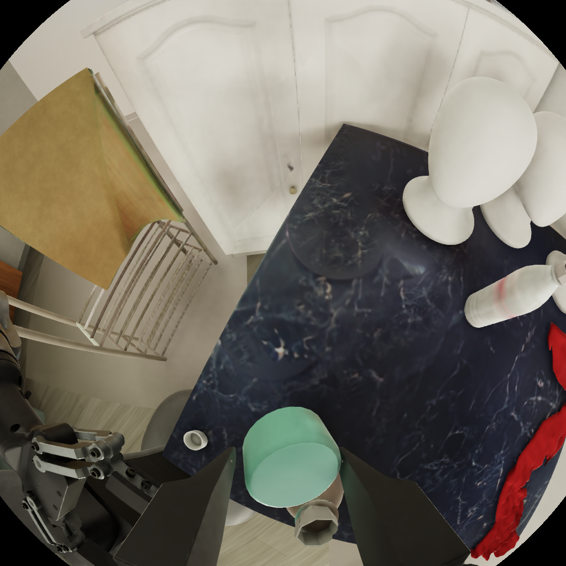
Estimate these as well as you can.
Along the hand's own axes, what displacement gets it to the white plastic bottle near x=500, y=299? Use a full sentence.
The displacement from the fingertips to the white plastic bottle near x=500, y=299 in the end-effector frame is 299 mm to the right, 55 mm up and 166 mm forward.
